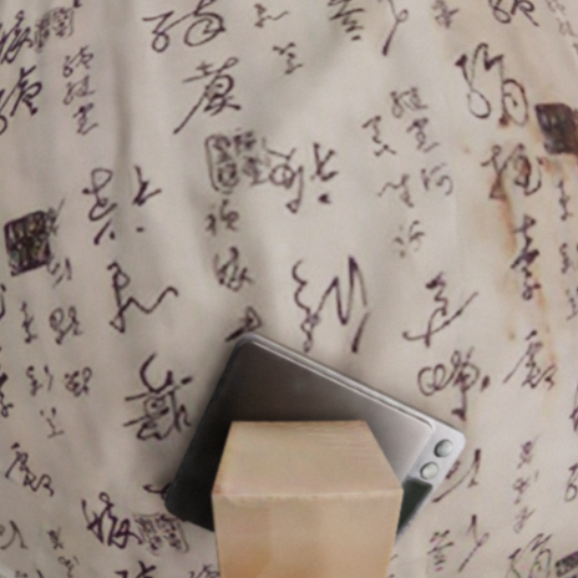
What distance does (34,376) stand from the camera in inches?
6.92

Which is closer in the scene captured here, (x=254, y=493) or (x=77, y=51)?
(x=254, y=493)

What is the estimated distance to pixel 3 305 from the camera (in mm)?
174

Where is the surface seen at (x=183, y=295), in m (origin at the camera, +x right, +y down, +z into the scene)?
(-0.049, 0.003, 0.173)

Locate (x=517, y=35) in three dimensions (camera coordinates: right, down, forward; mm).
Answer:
(135, -156, 167)

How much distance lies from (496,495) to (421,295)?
13.1 cm

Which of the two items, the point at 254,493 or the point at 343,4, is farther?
the point at 343,4

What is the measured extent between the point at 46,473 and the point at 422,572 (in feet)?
0.806

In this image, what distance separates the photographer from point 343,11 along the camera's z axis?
16.7 cm

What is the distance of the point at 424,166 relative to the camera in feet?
0.575

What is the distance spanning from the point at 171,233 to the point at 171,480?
126 millimetres

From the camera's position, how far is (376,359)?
0.571 ft

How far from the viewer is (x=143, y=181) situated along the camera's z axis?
16.9 centimetres

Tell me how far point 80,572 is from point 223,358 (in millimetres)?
194

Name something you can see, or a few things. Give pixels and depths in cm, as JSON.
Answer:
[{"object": "light wooden block", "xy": [329, 497], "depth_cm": 10.1}]

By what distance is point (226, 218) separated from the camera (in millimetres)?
170

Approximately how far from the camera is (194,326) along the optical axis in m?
0.177
